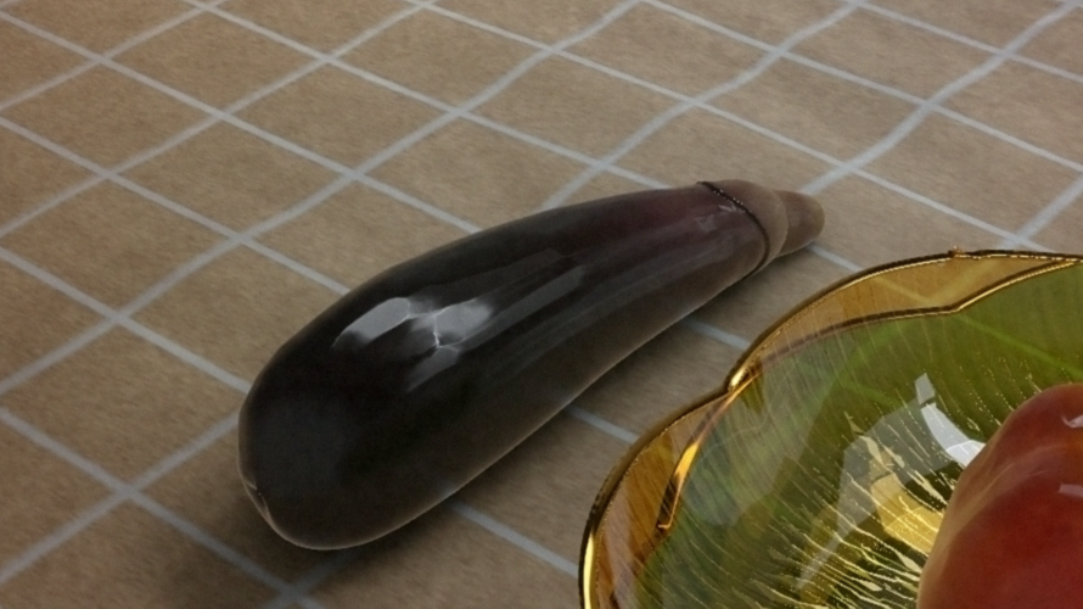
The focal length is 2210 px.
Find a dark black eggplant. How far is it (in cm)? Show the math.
Pixel: (370, 374)
Edges: (456, 238), (570, 401)
Size in the image = sqrt((570 - 456)^2 + (401 - 238)^2) = 199 px
True size ≈ 4.1 cm
Depth = focal length * true size / size in the image = 2210 * 4.1 / 199 = 45.5 cm
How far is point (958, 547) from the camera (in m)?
0.328
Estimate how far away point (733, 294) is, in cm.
49.9
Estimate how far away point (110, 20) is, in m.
0.619
